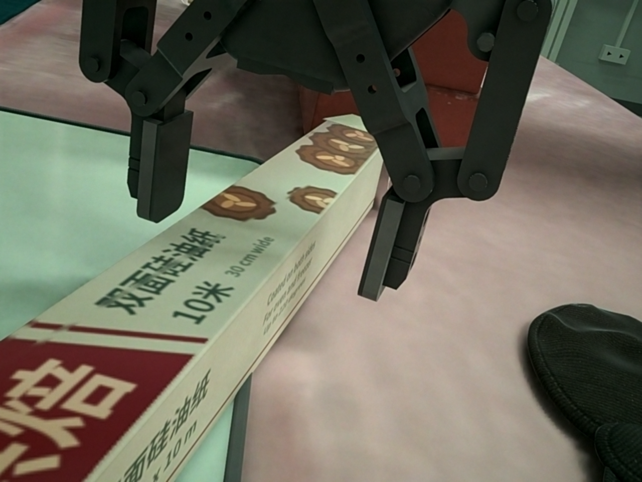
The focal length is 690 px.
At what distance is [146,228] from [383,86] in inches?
5.72

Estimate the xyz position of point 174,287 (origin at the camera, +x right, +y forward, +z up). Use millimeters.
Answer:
(-40, 189, -13)

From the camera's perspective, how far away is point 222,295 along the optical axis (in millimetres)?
191

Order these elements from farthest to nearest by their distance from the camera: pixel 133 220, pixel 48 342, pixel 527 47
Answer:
pixel 133 220 → pixel 527 47 → pixel 48 342

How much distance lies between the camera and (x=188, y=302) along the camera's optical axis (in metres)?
0.18

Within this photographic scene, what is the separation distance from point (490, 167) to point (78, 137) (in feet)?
0.82

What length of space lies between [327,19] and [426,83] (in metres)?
0.26

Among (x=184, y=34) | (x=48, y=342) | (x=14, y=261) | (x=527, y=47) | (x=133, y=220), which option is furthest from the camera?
(x=133, y=220)

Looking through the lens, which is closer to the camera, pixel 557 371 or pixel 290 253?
pixel 290 253

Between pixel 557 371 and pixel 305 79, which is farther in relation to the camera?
pixel 557 371

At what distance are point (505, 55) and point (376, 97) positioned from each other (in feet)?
0.12

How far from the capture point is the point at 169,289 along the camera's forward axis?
0.616 feet

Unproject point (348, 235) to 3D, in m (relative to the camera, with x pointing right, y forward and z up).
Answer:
(0.013, 0.331, 0.003)

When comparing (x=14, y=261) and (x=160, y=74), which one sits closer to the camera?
(x=160, y=74)

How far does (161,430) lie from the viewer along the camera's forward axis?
15.4cm

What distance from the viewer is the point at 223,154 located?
0.39 meters

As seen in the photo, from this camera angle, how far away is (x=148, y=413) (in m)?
0.14

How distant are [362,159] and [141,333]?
179mm

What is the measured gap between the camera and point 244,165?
1.261 feet

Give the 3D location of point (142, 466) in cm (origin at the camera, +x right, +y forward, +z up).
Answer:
(-3.9, 15.0, -4.8)

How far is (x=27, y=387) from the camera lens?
0.14m

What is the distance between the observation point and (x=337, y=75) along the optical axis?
0.660 ft
